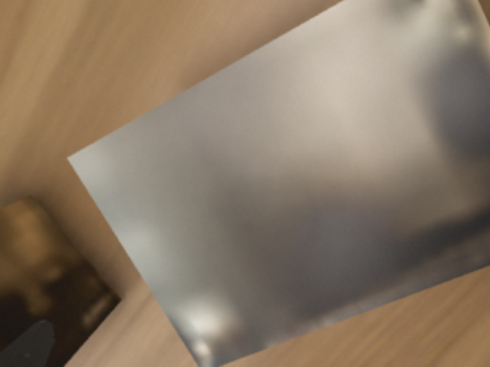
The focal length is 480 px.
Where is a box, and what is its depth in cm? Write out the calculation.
Position in the image: (339, 192)
Endpoints: (259, 48), (375, 308)
Apparent size = √((375 - 259)² + (308 - 48)²) = 285 px
Physical size ≈ 9.5 cm
Distance from the camera = focal length · physical size / apparent size = 480 · 9.5 / 285 = 16.0 cm
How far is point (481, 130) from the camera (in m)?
0.143
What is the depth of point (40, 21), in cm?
25.9
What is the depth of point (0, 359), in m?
0.090
